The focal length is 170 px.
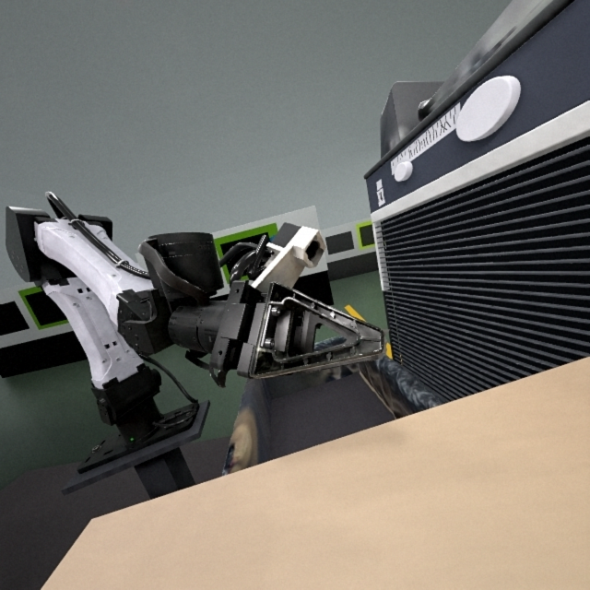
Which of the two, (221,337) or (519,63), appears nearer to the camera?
(221,337)

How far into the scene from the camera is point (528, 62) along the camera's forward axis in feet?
0.625

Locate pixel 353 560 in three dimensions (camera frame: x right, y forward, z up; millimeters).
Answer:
(23, 68, -106)

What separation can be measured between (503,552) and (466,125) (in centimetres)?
41.2

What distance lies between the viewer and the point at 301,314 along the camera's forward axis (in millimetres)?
176

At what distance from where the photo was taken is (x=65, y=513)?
95.1cm

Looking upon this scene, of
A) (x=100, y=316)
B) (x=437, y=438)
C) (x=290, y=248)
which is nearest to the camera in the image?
(x=437, y=438)

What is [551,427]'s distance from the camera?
94 mm

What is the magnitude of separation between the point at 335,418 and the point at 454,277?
57.8cm

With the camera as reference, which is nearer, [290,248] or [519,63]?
[290,248]

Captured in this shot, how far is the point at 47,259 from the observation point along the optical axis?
258mm

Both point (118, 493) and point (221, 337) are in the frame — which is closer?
point (221, 337)

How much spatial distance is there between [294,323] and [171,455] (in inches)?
18.61

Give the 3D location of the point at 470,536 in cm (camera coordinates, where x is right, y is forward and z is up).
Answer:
(6.9, 6.7, -9.5)

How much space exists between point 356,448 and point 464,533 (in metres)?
0.048

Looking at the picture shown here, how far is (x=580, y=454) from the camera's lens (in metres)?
0.082

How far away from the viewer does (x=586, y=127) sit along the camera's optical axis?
0.168 meters

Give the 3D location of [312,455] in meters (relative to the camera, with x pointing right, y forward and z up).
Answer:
(0.011, 0.108, -0.102)

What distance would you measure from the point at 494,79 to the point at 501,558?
1.373 ft

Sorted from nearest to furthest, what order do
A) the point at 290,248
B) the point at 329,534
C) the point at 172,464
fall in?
1. the point at 329,534
2. the point at 290,248
3. the point at 172,464

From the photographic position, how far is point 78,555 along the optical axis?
0.089 m

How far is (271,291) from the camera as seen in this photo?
0.380ft

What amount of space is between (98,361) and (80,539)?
297mm
